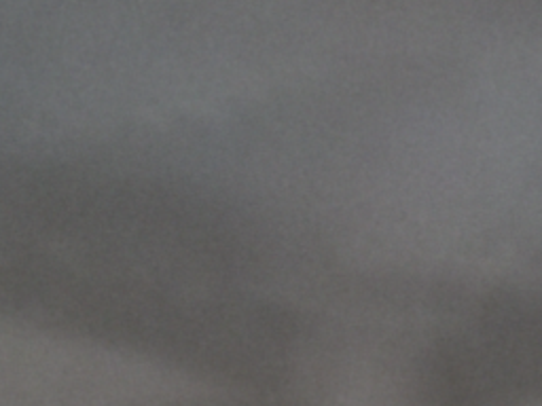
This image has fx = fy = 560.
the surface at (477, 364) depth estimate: 7.4 in
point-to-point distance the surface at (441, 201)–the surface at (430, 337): 2.0 in
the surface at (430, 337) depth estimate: 7.3 in
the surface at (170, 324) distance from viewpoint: 7.8 in
